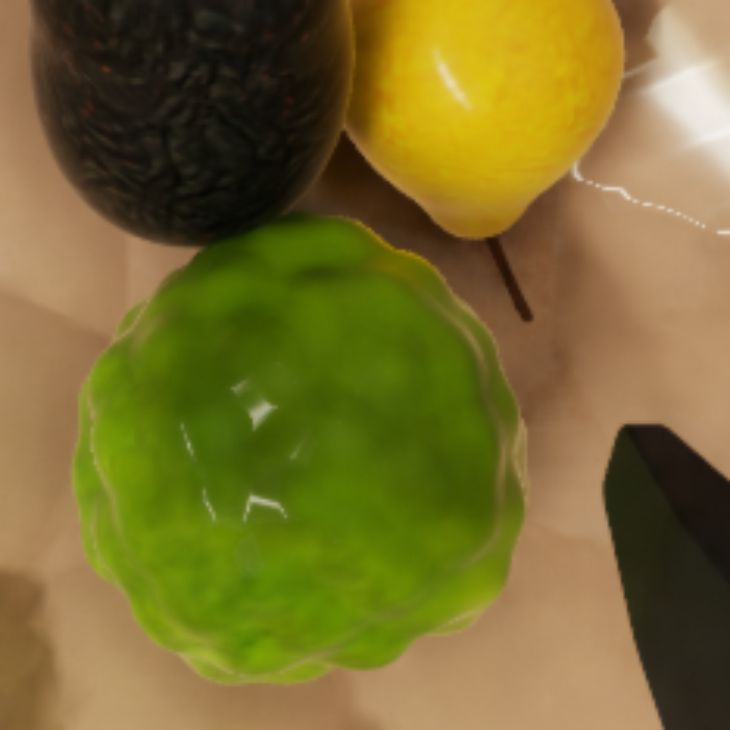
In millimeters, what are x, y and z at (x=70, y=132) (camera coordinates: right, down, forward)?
(-47, -37, 176)

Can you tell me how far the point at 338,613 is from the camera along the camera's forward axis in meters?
0.175

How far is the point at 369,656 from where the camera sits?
0.605ft

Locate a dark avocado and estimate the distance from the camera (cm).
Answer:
(238, 51), 15.7 cm

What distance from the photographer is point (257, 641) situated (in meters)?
0.177

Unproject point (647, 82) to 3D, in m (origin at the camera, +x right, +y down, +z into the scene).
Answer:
(0.057, -0.058, 0.238)

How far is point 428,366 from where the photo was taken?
6.77 inches

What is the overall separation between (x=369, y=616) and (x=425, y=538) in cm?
1.5

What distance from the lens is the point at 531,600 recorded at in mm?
234

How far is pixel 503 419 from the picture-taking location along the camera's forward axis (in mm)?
181

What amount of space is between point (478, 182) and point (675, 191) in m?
0.056

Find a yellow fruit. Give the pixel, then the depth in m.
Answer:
(450, 95), 0.193 m

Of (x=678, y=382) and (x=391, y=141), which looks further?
(x=678, y=382)

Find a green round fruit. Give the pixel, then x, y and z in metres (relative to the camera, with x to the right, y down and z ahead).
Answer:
(313, 500), at (-0.007, 0.018, 0.163)

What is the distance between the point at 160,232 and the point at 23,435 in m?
0.049

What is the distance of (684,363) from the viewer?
0.242 m

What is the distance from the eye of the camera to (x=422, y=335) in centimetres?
17.4

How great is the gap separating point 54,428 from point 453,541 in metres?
0.083
